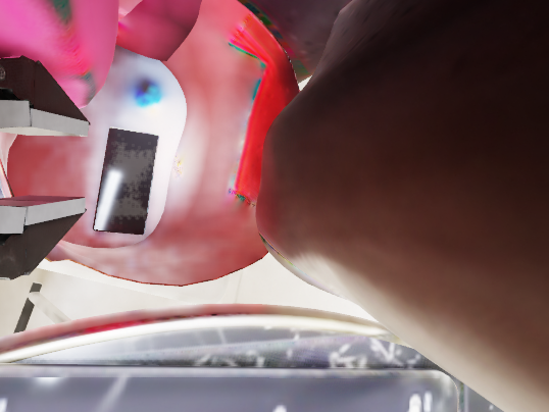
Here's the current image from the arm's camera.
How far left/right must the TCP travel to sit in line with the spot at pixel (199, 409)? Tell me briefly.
5.9 cm right, roughly.

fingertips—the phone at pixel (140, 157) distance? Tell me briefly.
Something like 35.7 cm.

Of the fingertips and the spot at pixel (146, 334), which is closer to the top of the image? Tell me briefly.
The fingertips are closer to the top edge than the spot at pixel (146, 334).

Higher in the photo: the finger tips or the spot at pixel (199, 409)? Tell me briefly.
The finger tips are higher in the photo.

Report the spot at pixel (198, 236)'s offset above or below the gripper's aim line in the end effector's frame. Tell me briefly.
It's 7.9 cm down in the gripper's frame.

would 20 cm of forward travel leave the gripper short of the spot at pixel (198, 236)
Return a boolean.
True

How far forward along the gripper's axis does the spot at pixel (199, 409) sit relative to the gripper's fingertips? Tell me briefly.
Roughly 1.2 cm ahead of the tips.

